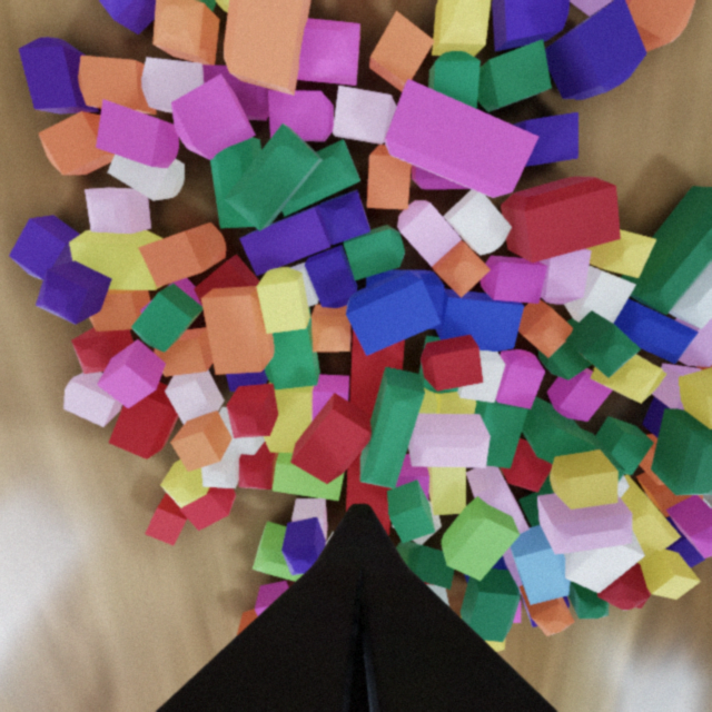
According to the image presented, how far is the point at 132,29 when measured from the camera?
3.46 inches

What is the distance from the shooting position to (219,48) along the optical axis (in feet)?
0.302

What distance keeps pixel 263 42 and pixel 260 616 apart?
3.31 inches

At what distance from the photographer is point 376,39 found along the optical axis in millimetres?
91

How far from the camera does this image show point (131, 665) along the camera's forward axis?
15.5cm

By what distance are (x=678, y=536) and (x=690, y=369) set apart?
43 millimetres

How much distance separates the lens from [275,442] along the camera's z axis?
0.371ft

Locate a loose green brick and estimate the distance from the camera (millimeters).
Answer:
(599,332), 93 millimeters

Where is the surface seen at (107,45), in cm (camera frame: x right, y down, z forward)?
(-4.8, -6.0, 9.2)

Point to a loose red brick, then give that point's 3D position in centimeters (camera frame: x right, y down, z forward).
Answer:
(313, 455), at (-0.9, 2.1, 10.3)

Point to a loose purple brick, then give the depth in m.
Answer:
[577, 61], 0.081 m

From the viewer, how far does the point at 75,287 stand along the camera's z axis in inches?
3.54

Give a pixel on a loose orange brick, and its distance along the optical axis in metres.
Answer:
(203, 431), 0.101 metres

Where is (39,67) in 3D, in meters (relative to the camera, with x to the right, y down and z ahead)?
(-0.057, -0.052, 0.086)

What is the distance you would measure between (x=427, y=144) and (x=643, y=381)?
2.43 inches

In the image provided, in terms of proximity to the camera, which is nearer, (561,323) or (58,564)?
(561,323)

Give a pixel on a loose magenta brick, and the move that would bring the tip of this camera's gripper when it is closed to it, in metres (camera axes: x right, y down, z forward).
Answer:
(467, 140), offset (0.018, -0.077, -0.032)

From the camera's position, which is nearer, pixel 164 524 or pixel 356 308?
pixel 356 308

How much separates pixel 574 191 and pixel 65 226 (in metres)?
0.103

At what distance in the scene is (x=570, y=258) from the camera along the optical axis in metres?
0.097

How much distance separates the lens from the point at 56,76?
8.6 centimetres
